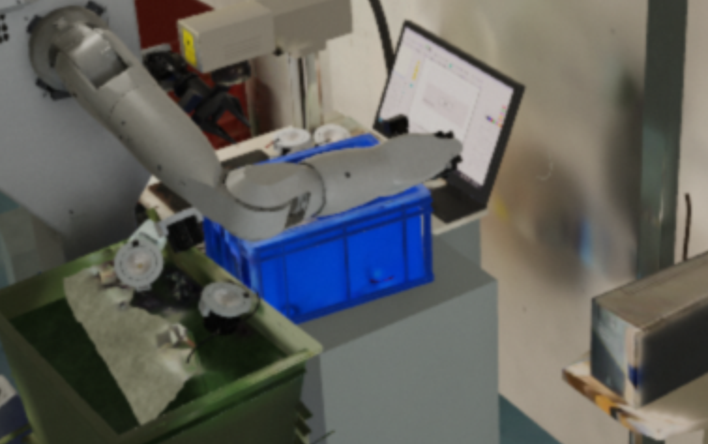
> Say the depth of the computer box at pixel (x=649, y=355). Report lengths in feet.
9.0
> I'd like the distance from the camera to the led light at pixel (x=220, y=311). Report lengths in feet.
8.5
> From the camera's point of view, is the point at (x=180, y=139) more than 10 ft away?
No
